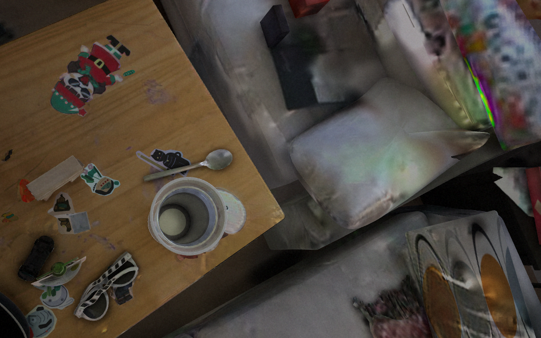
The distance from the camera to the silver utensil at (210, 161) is 96 cm.
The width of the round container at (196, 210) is 9 cm.
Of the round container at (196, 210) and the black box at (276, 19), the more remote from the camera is the black box.
